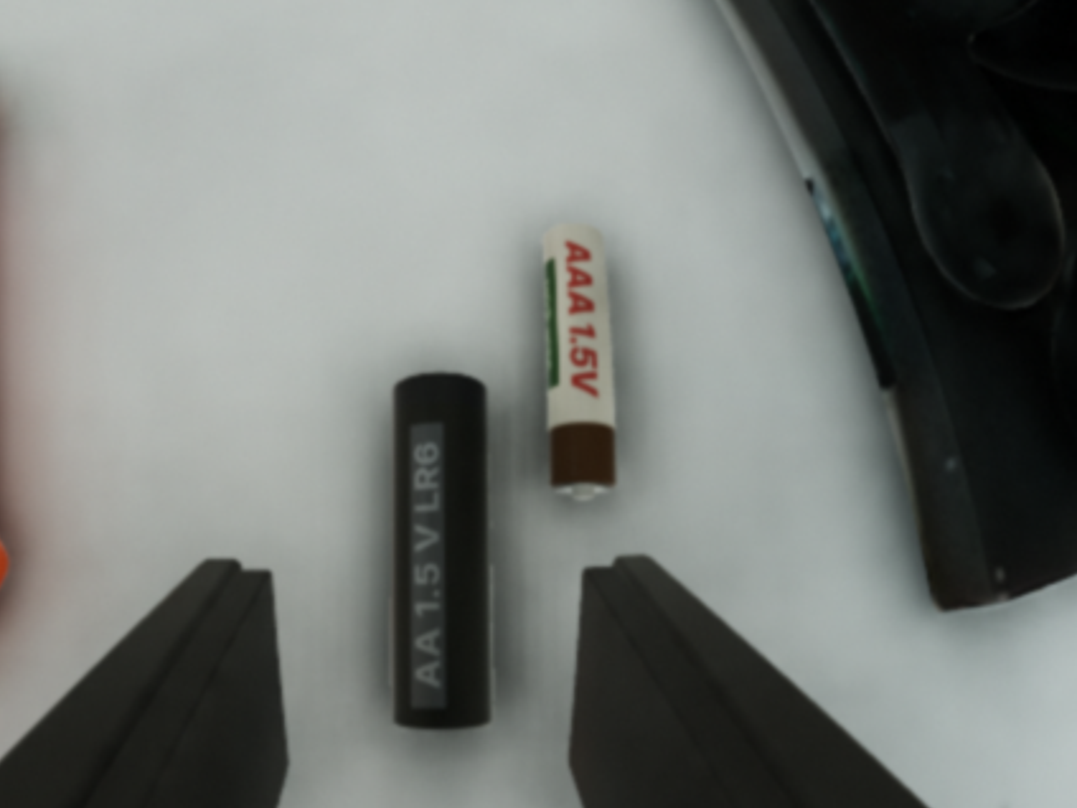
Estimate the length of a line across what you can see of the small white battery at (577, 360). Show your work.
Actual size ≈ 1.0 cm
Endpoints: (546, 361), (612, 359)
Size in pixels = √((612 − 546)² + (361 − 359)²) = 66 px
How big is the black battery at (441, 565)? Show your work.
Actual size ≈ 4.8 cm
Endpoints: (441, 371), (441, 729)
Size in pixels = 729 − 371 = 358 px
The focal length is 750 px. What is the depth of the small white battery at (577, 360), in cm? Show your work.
Depth = focal length × actual size / size in pixels = 750 × 1.0 / 66 = 11.4 cm
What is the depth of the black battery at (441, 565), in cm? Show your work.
Depth = focal length × actual size / size in pixels = 750 × 4.8 / 358 = 10.1 cm
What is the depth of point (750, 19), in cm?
12.9
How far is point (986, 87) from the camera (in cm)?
9.0
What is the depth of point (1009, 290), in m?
0.092
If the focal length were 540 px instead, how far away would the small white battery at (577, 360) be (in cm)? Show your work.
Depth = focal length × actual size / size in pixels = 540 × 1.0 / 66 = 8.2 cm
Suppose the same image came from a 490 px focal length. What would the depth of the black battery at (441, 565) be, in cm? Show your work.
Depth = focal length × actual size / size in pixels = 490 × 4.8 / 358 = 6.6 cm
